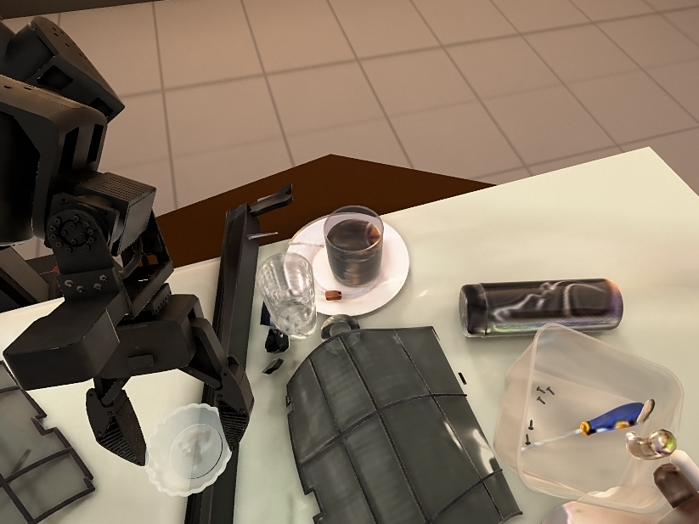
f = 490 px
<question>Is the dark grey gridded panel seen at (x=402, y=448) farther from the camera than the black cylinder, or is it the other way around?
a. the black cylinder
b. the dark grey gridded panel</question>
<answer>a</answer>
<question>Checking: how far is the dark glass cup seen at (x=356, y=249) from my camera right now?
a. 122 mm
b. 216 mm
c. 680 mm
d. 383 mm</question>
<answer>c</answer>
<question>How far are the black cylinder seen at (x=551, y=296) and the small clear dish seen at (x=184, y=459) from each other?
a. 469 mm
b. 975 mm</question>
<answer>a</answer>
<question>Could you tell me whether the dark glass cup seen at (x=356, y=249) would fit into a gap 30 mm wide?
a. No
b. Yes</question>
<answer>a</answer>
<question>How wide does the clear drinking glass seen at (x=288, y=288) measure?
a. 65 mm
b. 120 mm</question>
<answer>a</answer>
